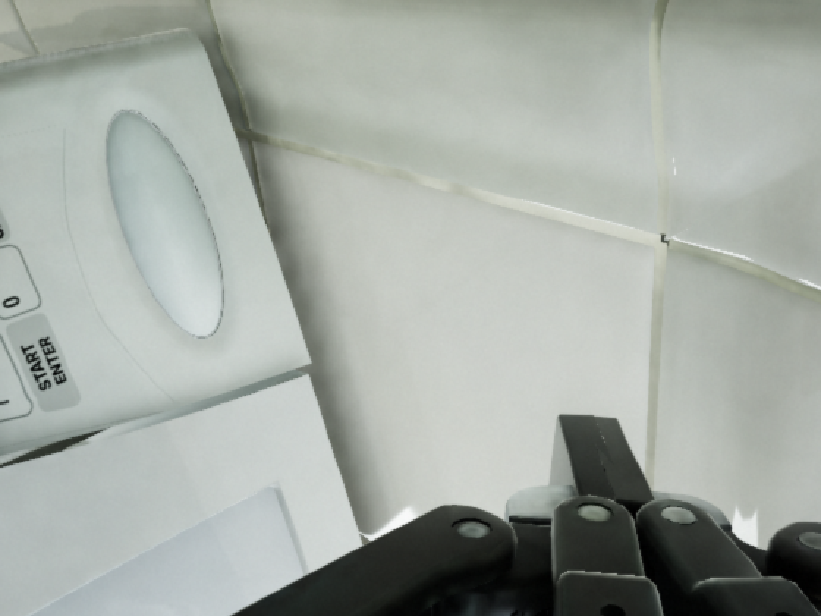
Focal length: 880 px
Question: Out of pixel (521,283) and pixel (87,451), which is closer to the end effector?
Answer: pixel (521,283)

Question: Would pixel (650,453) remain out ahead of the end effector after it moves 0.08 m forward?
Answer: No

Question: Relative to the hand, does pixel (650,453) fall on the left or right?
Answer: right

